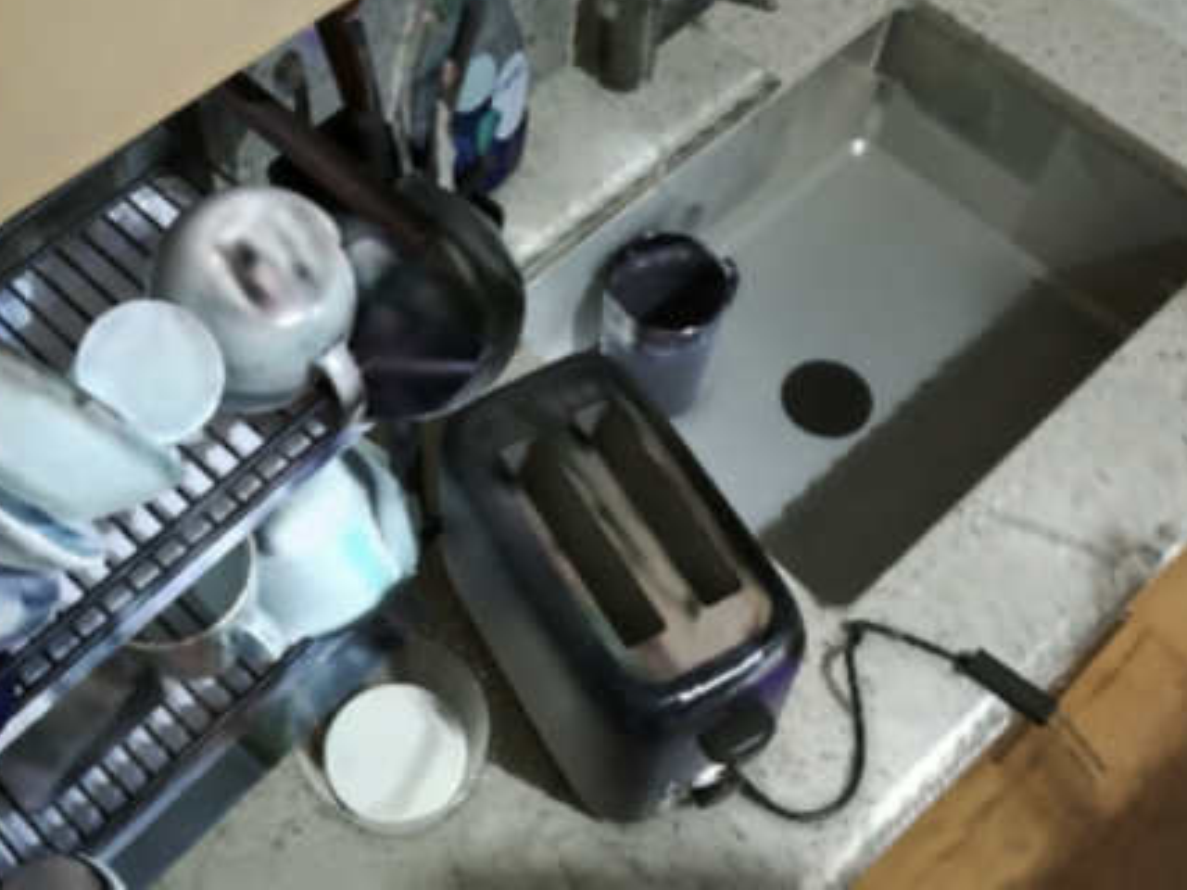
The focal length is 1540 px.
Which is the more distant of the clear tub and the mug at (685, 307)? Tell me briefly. The more distant is the mug.
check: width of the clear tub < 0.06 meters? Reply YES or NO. NO
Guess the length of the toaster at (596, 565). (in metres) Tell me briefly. My estimate is 0.292 meters.
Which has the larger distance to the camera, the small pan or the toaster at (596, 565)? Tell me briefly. That's the toaster.
